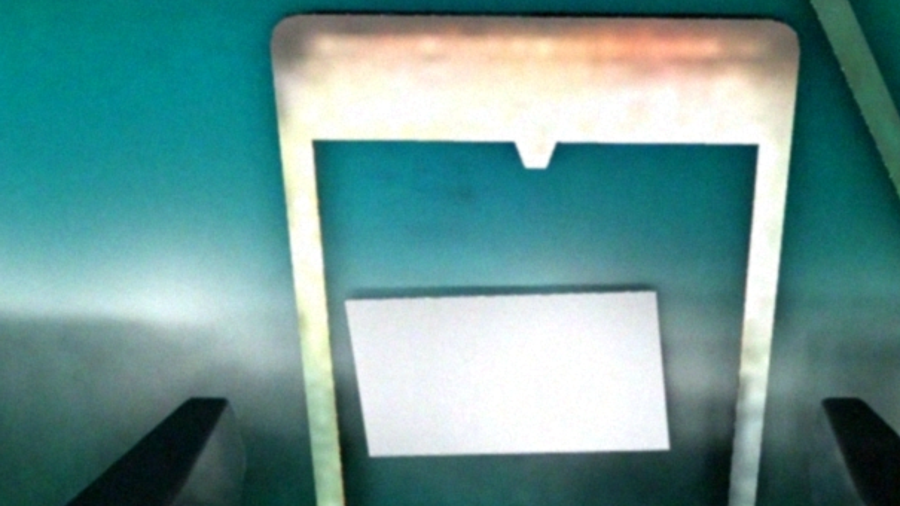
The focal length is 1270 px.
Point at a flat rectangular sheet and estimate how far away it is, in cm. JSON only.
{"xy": [571, 375], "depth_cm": 13.5}
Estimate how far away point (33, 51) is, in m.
0.121
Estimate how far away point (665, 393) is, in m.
0.139
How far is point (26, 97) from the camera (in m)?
0.123
